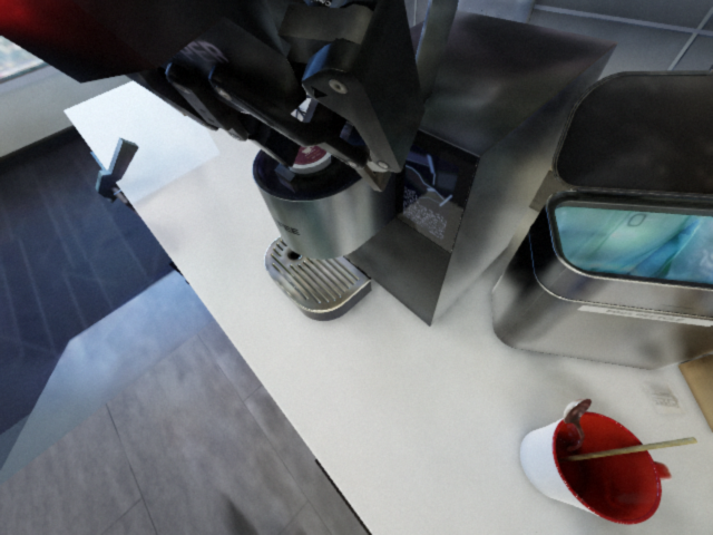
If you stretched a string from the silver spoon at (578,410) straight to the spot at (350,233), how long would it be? 29.6 cm.
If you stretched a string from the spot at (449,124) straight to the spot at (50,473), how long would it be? 190.7 cm.
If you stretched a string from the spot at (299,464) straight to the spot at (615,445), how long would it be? 111.8 cm.
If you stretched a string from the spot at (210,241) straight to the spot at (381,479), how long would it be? 55.6 cm.
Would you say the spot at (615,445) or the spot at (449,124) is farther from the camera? The spot at (615,445).
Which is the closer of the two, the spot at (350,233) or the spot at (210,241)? The spot at (350,233).
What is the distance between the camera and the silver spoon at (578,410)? 29.7 cm.
